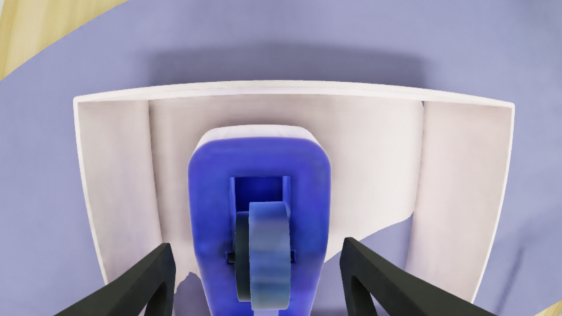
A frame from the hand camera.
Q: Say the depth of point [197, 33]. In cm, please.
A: Roughly 13.1 centimetres
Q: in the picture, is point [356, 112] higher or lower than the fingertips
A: Higher
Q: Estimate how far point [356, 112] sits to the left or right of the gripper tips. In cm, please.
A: 5.2 centimetres to the right
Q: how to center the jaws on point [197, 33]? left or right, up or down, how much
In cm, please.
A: 2.8 centimetres to the left, 7.7 centimetres up
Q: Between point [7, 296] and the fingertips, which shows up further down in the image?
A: Point [7, 296]
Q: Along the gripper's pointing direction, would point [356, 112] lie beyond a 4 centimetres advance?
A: Yes
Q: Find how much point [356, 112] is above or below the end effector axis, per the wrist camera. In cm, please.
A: 3.8 centimetres up
